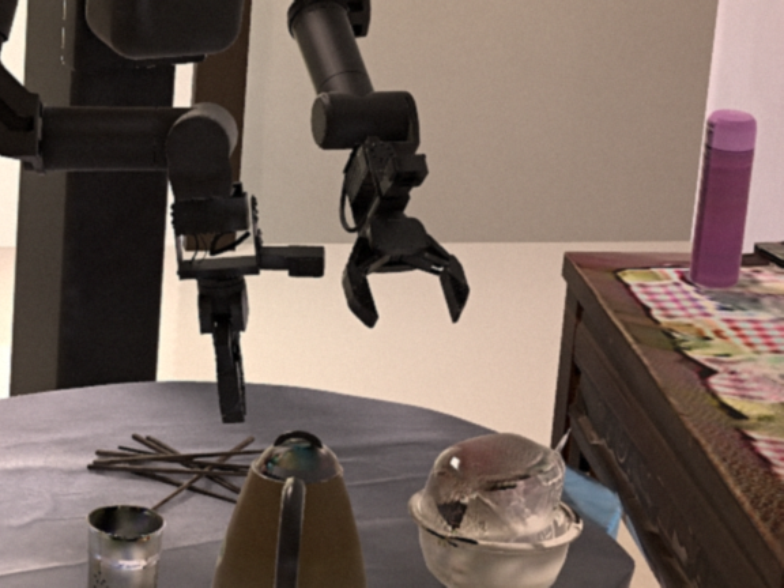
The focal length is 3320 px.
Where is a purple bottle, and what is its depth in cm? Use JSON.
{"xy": [726, 256], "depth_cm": 410.8}
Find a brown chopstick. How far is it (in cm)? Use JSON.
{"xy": [110, 462], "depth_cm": 396.3}
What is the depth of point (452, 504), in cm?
365.7
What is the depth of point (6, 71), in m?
3.831
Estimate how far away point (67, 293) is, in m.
4.335
